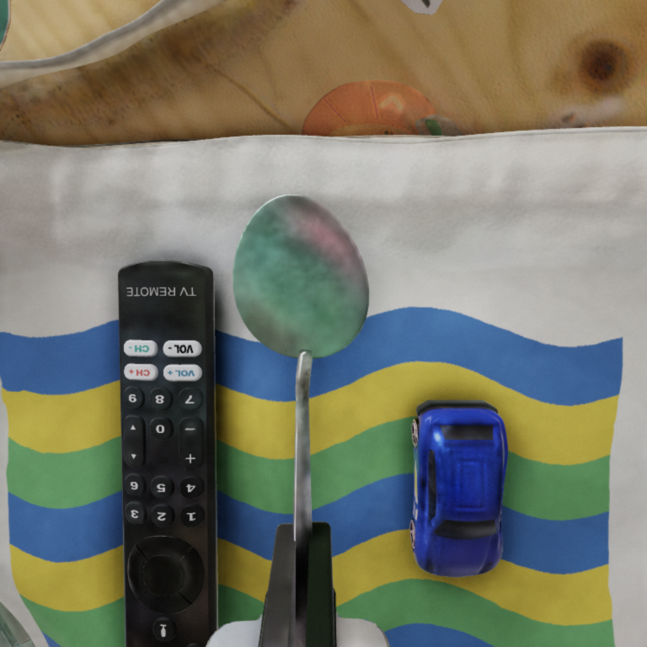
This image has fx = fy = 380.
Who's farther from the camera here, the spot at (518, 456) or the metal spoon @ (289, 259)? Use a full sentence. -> Out of the spot at (518, 456) and the metal spoon @ (289, 259), the one further from the camera is the spot at (518, 456).
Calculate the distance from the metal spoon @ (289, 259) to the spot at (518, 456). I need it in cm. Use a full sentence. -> The distance from the metal spoon @ (289, 259) to the spot at (518, 456) is 12.3 centimetres.
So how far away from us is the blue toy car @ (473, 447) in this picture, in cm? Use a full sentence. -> The z-distance from the camera to the blue toy car @ (473, 447) is 13.2 centimetres.
